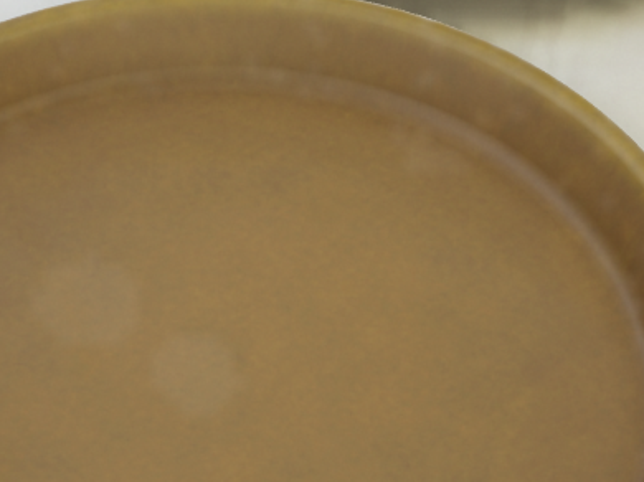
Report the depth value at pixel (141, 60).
1.71 m
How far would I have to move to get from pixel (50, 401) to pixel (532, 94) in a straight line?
0.20 m
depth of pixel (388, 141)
1.69 m
